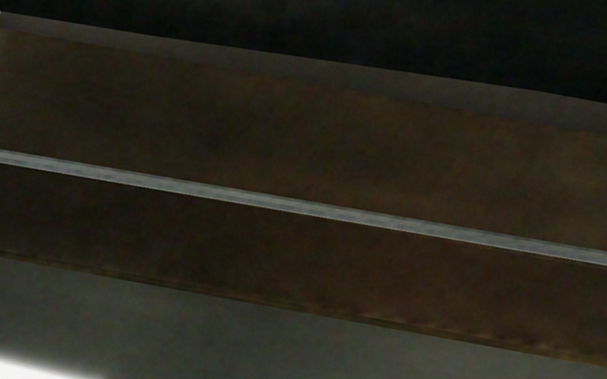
Between the spot at pixel column 117, row 178 and the spot at pixel column 486, row 290, the one closer to the camera is the spot at pixel column 117, row 178.
Between the spot at pixel column 536, row 251 and the spot at pixel column 351, row 292, the one closer to the camera is the spot at pixel column 536, row 251.
Between the spot at pixel column 425, row 24 and the spot at pixel column 488, row 289, the one closer to the camera is the spot at pixel column 425, row 24.
Going straight from the spot at pixel column 117, row 178 to the spot at pixel column 536, row 251 covers 0.066 metres.
The distance between the lens and the spot at pixel column 385, row 312 is 0.397 metres.
